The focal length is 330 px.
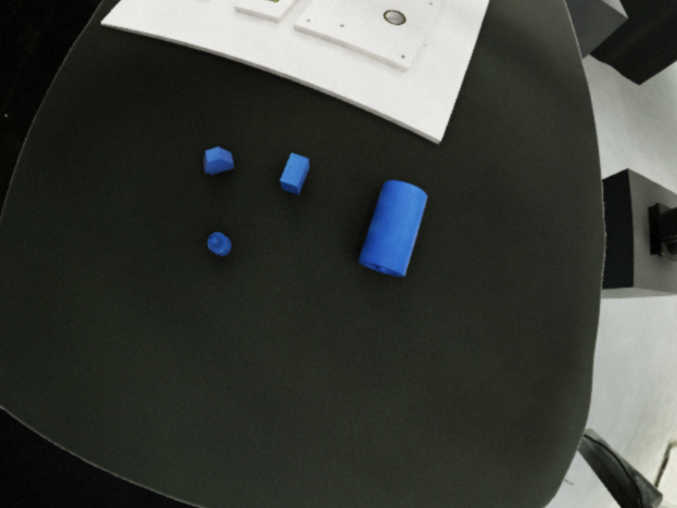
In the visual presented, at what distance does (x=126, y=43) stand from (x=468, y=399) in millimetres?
455

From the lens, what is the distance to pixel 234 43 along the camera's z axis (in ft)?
0.794

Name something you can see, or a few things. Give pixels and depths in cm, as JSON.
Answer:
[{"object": "white task board", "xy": [416, 30], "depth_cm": 24.8}, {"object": "blue rectangular block", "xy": [294, 180], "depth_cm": 21.2}, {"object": "large blue cylinder", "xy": [390, 241], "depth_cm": 20.6}, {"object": "small blue block", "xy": [217, 161], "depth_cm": 21.2}]

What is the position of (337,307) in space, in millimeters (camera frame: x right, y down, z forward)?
(0, 38, 231)

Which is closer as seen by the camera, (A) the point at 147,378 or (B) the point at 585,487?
(A) the point at 147,378

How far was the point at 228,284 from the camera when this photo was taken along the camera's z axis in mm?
227

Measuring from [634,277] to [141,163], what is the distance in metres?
0.492

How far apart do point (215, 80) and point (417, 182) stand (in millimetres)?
191

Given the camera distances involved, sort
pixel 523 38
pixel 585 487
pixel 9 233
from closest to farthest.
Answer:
pixel 9 233 → pixel 523 38 → pixel 585 487

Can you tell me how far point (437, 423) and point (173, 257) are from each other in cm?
23.5

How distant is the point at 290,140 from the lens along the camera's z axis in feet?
0.794

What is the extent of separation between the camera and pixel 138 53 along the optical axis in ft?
0.791

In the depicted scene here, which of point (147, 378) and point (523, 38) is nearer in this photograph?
point (147, 378)

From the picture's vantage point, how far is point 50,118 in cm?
22.5

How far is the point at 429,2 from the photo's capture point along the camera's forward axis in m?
0.255

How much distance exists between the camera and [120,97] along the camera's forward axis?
0.235 meters

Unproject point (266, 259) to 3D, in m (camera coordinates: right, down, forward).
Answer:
(-0.051, 0.004, 0.231)

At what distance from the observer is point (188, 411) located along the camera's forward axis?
213 mm
